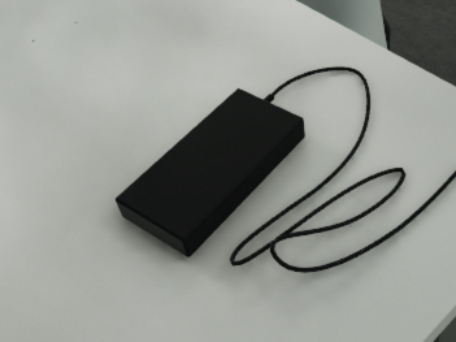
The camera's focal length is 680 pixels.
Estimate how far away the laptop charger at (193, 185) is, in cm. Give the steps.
Actual size ≈ 18.7 cm
Opposite edges: (147, 232), (274, 105)
Size in the image = √((274 - 147)² + (232 - 105)²) = 180 px
Distance from the camera = focal length · actual size / size in the image = 680 · 18.7 / 180 = 70.6 cm
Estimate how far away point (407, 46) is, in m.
2.006
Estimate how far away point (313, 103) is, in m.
0.762
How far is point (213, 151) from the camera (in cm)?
67.7
